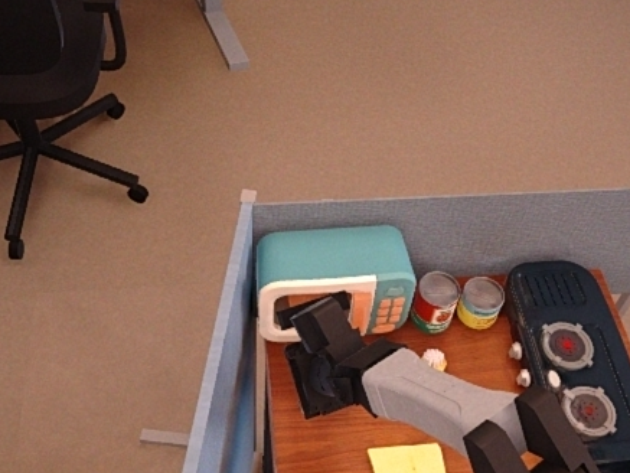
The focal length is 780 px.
| the spot at (325, 268)/the spot at (7, 238) closer to camera | The spot at (325, 268) |
| the tomato sauce can located at (427, 312) z distance from camera | 1.20 m |
| closest between the spot at (629, 470) and the spot at (182, 218) | The spot at (629, 470) |
| distance camera to the spot at (81, 416) | 1.89 m |
| the tomato sauce can located at (427, 312)–the spot at (81, 416) distance | 1.05 m |
| camera-nearest of the spot at (237, 32) and the spot at (368, 276) | The spot at (368, 276) |
